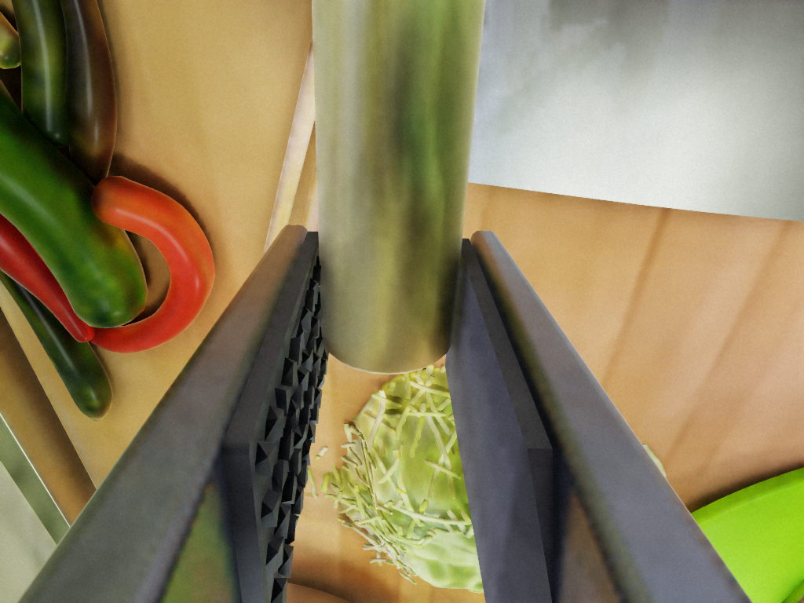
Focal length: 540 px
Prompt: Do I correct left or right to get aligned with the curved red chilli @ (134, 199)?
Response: Left

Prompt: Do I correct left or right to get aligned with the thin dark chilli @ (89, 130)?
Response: Left

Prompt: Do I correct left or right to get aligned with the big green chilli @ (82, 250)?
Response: Left

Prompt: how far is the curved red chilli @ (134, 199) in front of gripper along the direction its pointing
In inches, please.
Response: 3.6 in

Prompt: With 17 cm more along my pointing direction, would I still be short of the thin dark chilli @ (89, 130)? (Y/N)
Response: N

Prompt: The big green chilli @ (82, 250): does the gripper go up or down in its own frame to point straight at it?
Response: Down

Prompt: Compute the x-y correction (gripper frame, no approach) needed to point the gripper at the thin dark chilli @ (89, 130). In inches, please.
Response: 3.6 in left and 0.5 in up

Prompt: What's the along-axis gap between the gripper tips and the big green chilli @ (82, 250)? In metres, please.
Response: 0.087 m

